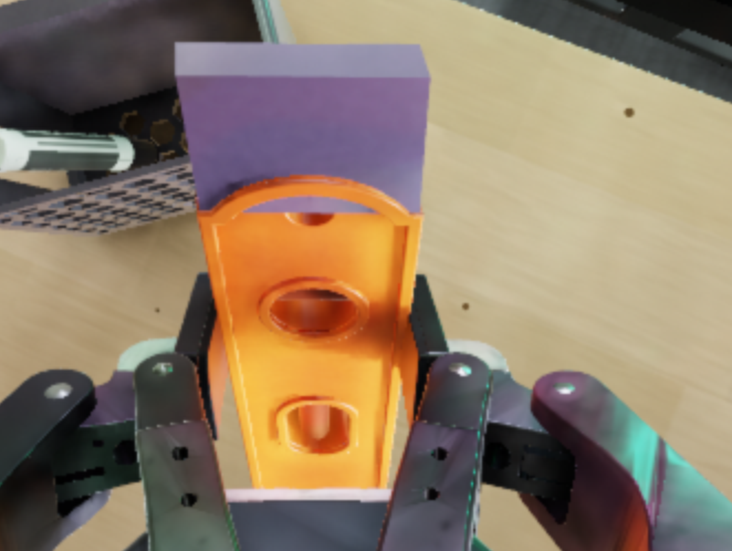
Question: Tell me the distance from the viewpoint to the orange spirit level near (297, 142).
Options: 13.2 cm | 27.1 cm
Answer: 13.2 cm

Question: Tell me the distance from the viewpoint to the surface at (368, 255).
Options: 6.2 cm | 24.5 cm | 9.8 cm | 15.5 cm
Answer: 15.5 cm

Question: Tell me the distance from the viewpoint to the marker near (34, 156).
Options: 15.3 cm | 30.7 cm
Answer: 30.7 cm

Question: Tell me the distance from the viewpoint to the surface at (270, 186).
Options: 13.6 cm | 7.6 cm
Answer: 13.6 cm

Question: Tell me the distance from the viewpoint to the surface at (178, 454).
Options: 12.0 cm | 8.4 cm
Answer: 12.0 cm

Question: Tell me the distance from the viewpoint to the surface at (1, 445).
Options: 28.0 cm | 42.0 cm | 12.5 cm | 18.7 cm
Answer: 12.5 cm

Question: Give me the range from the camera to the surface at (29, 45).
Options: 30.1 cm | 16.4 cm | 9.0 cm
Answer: 30.1 cm

